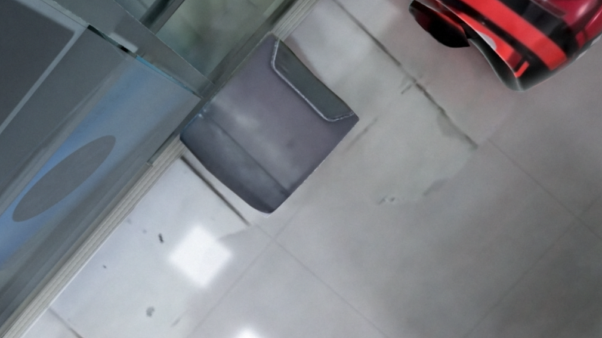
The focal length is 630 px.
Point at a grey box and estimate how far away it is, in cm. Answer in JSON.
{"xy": [241, 123], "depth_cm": 70.9}
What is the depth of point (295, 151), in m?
0.709
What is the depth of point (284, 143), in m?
0.709
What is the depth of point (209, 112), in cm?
71.0
